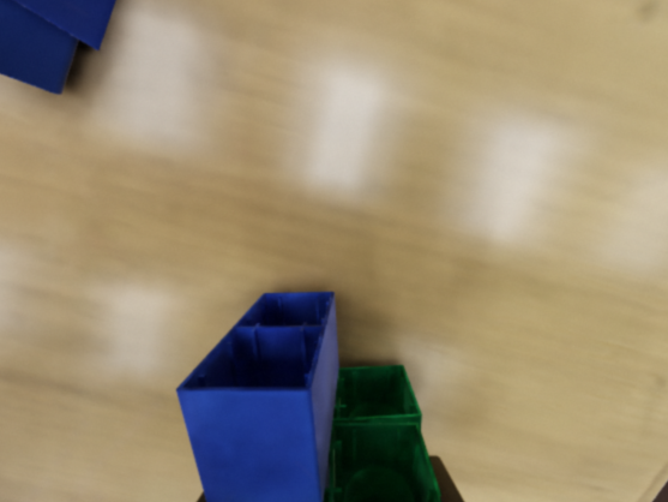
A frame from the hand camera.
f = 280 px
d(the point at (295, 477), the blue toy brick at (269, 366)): 3.6 centimetres.
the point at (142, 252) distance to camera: 12.9 centimetres.
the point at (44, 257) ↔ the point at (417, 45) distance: 17.8 centimetres.
